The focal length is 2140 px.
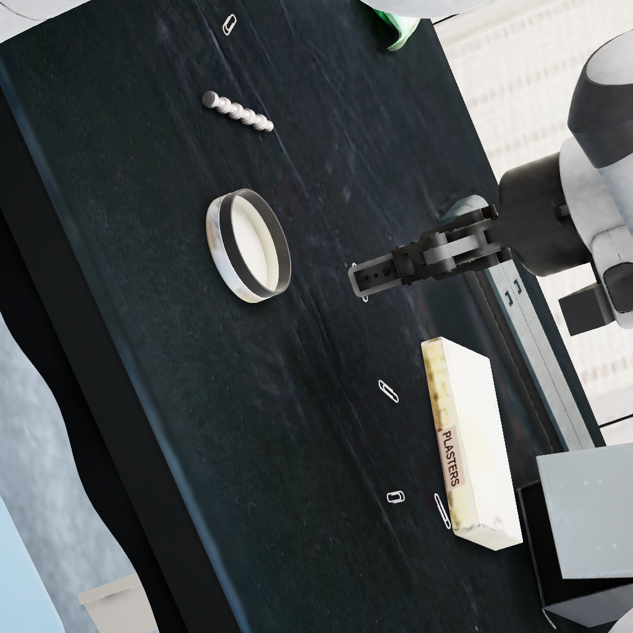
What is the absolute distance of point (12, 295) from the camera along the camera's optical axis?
126.9 cm

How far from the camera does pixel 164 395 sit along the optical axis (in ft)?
4.174

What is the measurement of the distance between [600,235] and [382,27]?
0.476 meters

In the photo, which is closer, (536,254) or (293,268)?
(536,254)

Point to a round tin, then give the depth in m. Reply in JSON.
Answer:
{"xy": [244, 253], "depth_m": 1.420}

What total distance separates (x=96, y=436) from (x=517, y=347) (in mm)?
579

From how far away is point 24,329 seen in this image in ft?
4.166

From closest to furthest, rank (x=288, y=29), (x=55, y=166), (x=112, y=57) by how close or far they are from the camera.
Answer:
1. (x=55, y=166)
2. (x=112, y=57)
3. (x=288, y=29)

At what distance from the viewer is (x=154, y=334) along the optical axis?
50.61 inches

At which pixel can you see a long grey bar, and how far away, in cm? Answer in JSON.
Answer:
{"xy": [528, 373], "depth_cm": 177.1}

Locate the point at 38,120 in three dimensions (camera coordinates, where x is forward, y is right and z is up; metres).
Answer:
(1.247, -0.162, 0.114)

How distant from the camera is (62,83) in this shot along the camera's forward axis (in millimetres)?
1285

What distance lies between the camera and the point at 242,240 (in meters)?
1.424

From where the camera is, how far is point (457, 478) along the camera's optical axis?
158.3cm

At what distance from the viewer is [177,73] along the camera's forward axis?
142.2cm

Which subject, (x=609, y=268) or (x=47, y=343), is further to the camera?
(x=609, y=268)

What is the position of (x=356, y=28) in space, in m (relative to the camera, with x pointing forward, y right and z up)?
(1.724, 0.032, 0.232)

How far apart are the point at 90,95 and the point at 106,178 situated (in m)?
0.055

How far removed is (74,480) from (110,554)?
0.097 m
